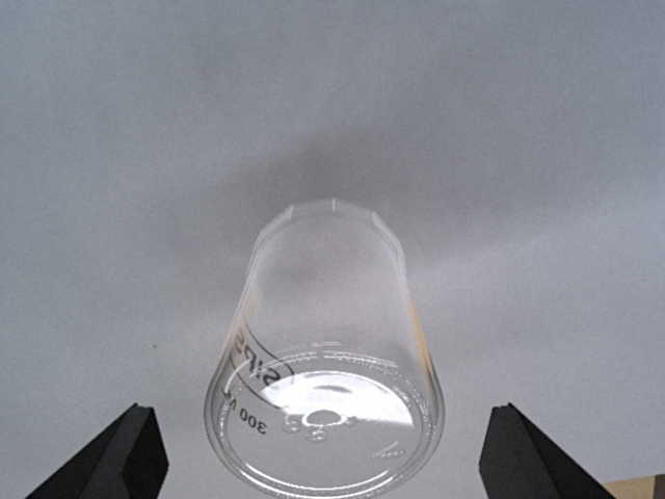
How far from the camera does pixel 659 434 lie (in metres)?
0.257

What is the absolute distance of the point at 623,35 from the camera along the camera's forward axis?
15.6 cm

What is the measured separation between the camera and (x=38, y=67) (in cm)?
16.1

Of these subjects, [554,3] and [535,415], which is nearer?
[554,3]

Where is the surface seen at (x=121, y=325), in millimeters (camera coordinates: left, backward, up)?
(115, -219, -42)

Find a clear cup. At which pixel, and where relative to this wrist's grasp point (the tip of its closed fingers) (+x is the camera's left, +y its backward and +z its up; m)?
(320, 291), offset (0.001, 0.018, 0.035)

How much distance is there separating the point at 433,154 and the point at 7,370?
265 mm

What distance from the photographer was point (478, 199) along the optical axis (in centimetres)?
18.6

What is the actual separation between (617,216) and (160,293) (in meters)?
0.228

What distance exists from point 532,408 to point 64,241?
0.277 m

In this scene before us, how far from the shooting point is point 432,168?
180 mm

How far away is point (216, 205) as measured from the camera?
0.188 meters

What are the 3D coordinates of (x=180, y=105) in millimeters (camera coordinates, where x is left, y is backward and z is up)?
(63, -168, 60)

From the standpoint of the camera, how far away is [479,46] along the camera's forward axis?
6.22 inches

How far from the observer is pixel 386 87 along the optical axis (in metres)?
0.165

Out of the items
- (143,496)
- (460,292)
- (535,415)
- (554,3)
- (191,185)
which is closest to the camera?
(143,496)

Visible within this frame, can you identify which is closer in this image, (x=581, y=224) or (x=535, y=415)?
(x=581, y=224)

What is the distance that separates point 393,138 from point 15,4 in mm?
154
